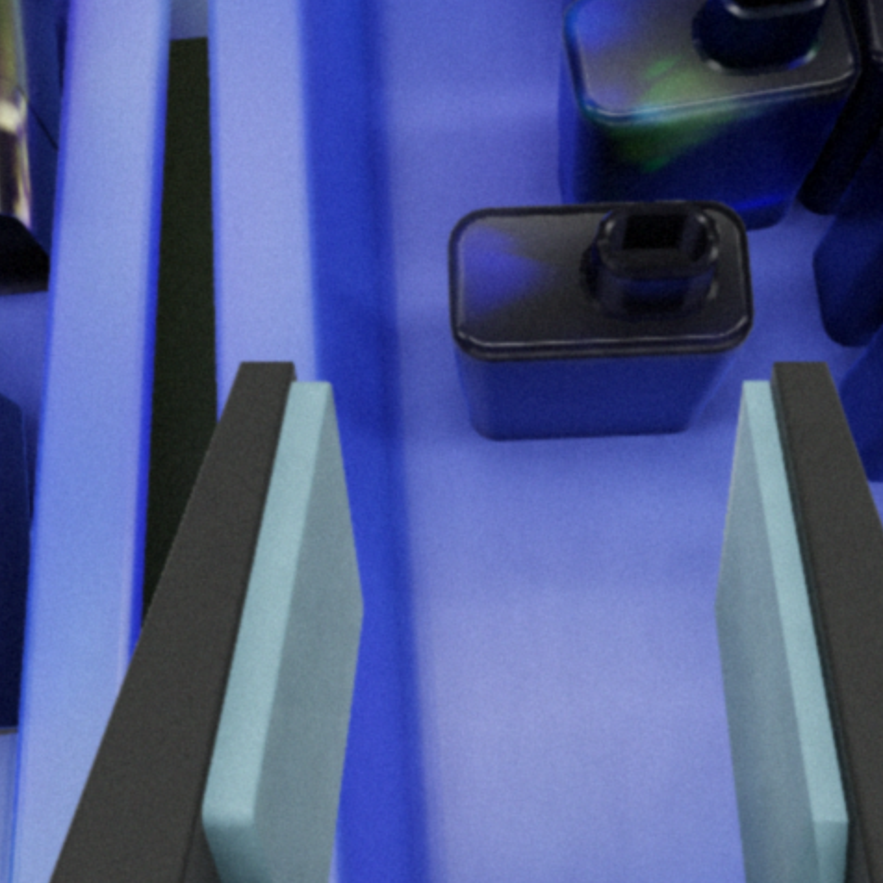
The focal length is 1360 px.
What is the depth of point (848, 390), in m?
0.24
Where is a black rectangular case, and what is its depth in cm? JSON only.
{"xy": [613, 277], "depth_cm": 17.9}
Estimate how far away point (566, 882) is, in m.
0.23
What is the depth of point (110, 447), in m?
0.21
